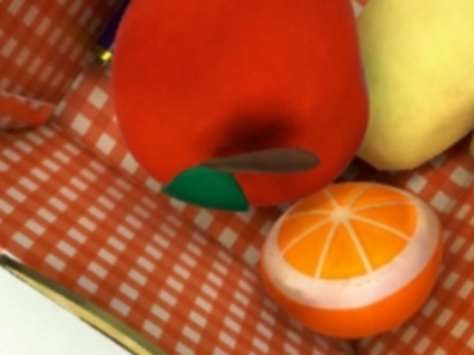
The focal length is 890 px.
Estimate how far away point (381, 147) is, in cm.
27.9
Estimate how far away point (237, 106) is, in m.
0.234
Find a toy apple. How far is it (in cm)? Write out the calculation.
Position in the image: (276, 98)
Opposite edges: (111, 95), (360, 51)
Size in the image = √((360 − 111)² + (95 − 51)²) = 253 px
Physical size ≈ 7.0 cm
Depth = focal length × physical size / size in the image = 890 × 7.0 / 253 = 24.6 cm
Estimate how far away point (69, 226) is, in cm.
25.8
